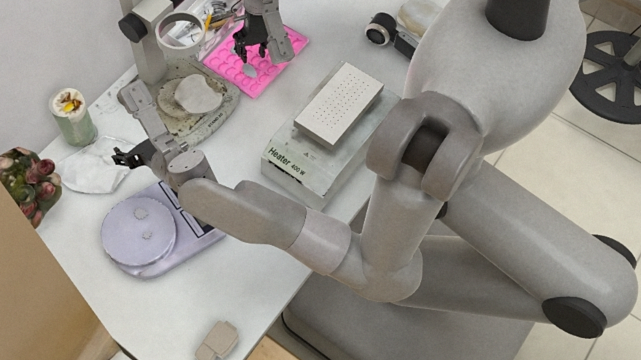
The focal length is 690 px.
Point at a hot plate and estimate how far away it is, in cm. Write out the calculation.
Pixel: (329, 153)
Endpoints: (286, 191), (371, 76)
Apparent size = √((371 - 286)² + (191 - 76)²) = 143 px
Actual size ≈ 27.6 cm
Distance = focal length × actual size / apparent size = 690 × 27.6 / 143 = 133.2 cm
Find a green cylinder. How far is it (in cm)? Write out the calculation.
Pixel: (67, 121)
Endpoints: (59, 89), (87, 144)
Apparent size = √((87 - 59)² + (144 - 89)²) = 62 px
Actual size ≈ 12.9 cm
Distance = focal length × actual size / apparent size = 690 × 12.9 / 62 = 143.6 cm
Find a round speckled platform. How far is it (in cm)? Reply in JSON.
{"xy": [170, 89], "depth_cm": 146.1}
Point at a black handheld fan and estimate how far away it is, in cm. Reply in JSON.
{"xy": [377, 34], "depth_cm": 151.7}
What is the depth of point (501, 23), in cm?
90.0
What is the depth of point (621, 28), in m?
2.549
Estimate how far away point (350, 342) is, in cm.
172.4
